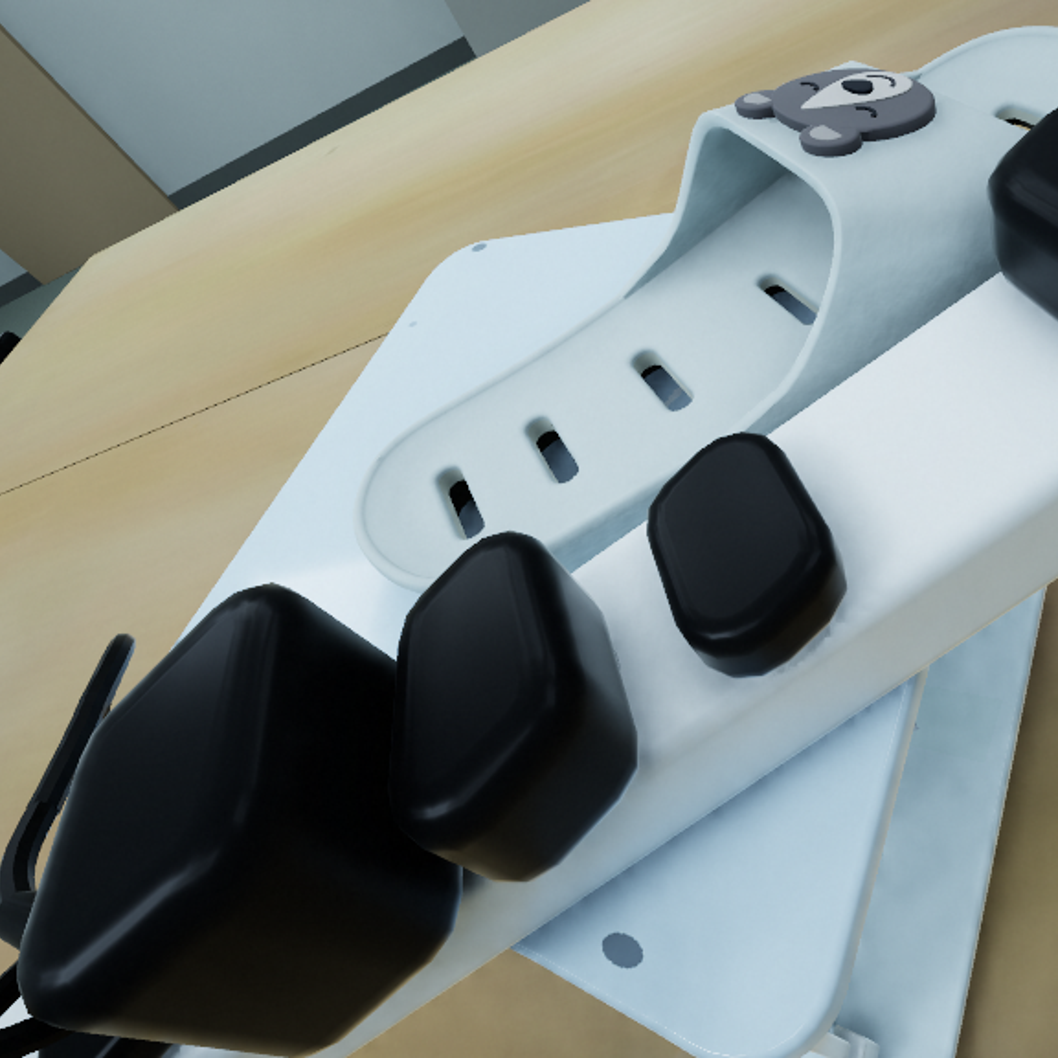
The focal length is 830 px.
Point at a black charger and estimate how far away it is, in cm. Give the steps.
Location: (474, 728)
Endpoints: (505, 881), (529, 534)
Size in the image = sqrt((529 - 505)^2 + (881 - 534)^2) = 348 px
Actual size: about 5.7 cm
Depth = focal length * actual size / size in the image = 830 * 5.7 / 348 = 13.6 cm
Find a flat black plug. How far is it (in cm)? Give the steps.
Location: (787, 561)
Endpoints: (667, 600), (818, 512)
Size in the image = sqrt((818 - 667)^2 + (600 - 512)^2) = 175 px
Actual size: about 3.0 cm
Depth = focal length * actual size / size in the image = 830 * 3.0 / 175 = 14.2 cm
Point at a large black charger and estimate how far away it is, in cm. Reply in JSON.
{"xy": [217, 768], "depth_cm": 11.2}
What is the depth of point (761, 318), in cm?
23.2
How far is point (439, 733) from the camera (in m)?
0.13
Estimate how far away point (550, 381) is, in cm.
25.3
